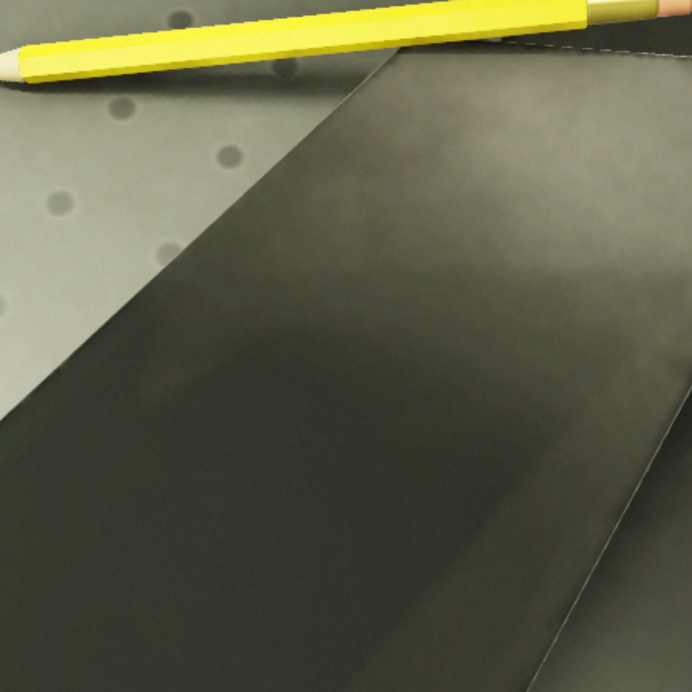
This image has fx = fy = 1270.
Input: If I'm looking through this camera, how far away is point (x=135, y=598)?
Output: 20.6 cm
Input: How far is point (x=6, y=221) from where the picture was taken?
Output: 24.8 cm
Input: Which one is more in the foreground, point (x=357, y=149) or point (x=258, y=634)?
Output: Point (x=258, y=634)
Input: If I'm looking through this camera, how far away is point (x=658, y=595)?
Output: 24.3 cm
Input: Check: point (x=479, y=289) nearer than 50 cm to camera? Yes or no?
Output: Yes
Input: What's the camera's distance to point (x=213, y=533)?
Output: 21.1 cm
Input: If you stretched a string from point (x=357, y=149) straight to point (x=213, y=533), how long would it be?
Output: 7.7 cm
